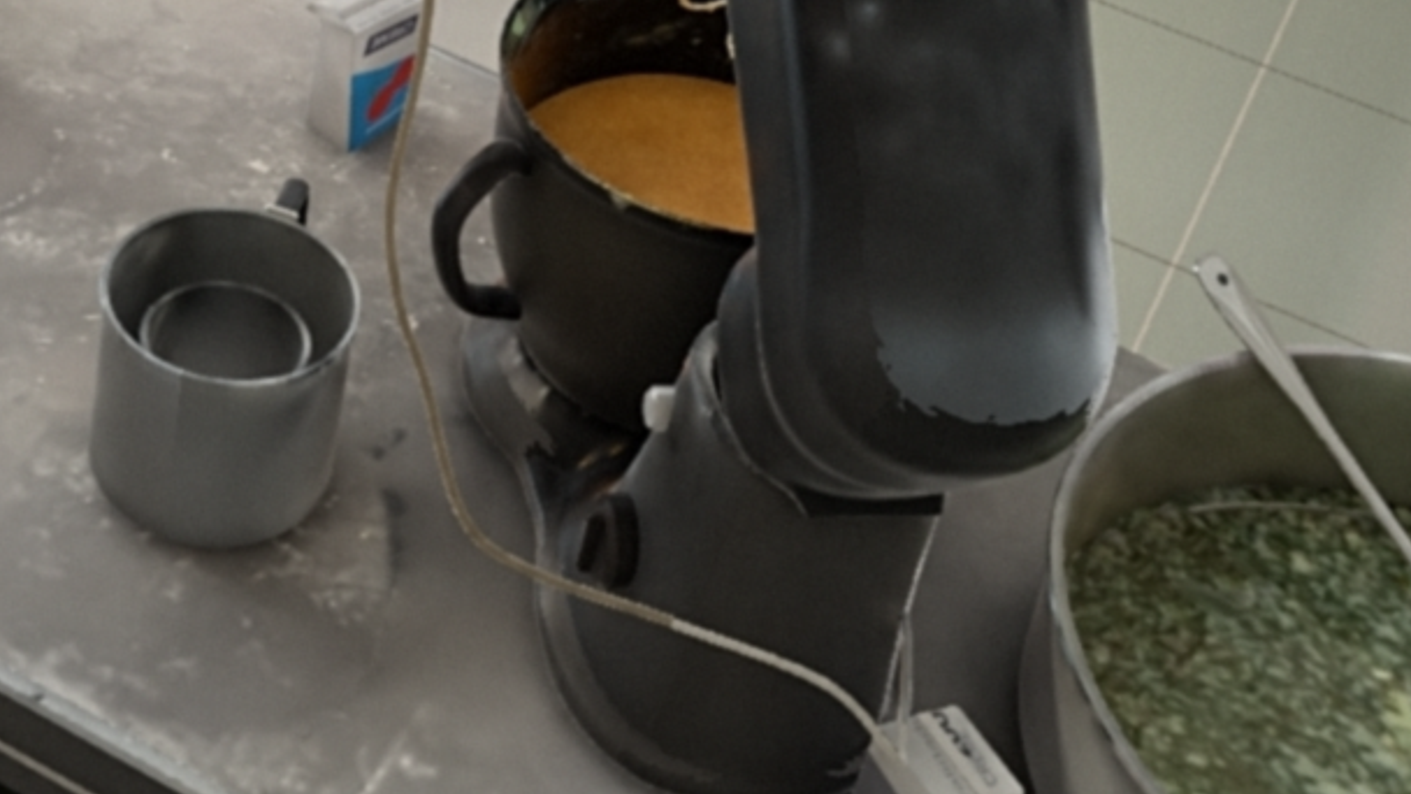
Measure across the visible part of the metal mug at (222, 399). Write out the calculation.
Real size ~ 16.6 cm
Edges: (211, 547), (237, 207)
Size in pixels = sqrt((237 - 211)**2 + (547 - 207)**2) = 341 px
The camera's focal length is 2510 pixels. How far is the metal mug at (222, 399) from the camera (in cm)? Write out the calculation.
Depth = focal length * real size / size in pixels = 2510 * 16.6 / 341 = 122.2 cm
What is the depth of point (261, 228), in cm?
124.3
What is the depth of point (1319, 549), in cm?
128.4
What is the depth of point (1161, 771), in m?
1.157
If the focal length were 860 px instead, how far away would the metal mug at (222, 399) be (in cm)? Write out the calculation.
Depth = focal length * real size / size in pixels = 860 * 16.6 / 341 = 41.9 cm
